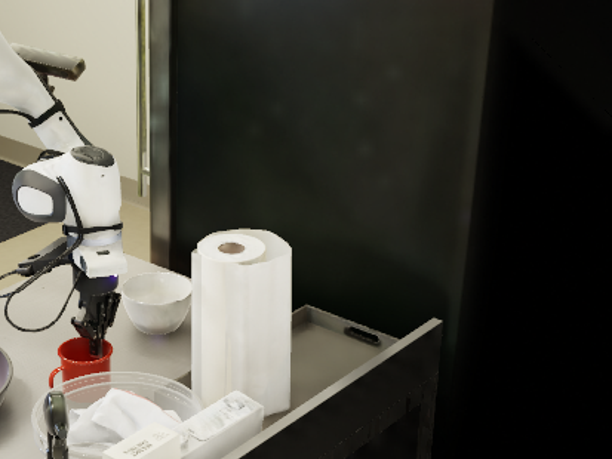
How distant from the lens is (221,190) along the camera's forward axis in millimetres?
2550

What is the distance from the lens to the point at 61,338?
2.33 m

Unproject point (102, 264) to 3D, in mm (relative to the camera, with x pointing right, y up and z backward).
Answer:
(-313, -54, -2026)

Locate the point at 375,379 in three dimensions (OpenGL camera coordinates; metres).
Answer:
(0.110, -0.238, -2.096)

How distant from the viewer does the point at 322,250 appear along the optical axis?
244.1cm

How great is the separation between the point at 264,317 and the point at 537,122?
630 millimetres

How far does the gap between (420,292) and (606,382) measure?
85.1 centimetres

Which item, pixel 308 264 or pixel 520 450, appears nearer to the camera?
pixel 308 264

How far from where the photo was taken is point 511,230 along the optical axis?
93.08 inches

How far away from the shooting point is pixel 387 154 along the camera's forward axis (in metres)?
2.28

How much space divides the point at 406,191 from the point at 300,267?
30.5 cm

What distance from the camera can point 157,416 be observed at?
76.12 inches

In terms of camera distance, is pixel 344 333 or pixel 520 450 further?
pixel 520 450

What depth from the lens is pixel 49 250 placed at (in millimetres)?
2115

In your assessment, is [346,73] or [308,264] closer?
[346,73]

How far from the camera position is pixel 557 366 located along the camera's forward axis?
107.63 inches

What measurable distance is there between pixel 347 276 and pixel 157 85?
0.54 meters
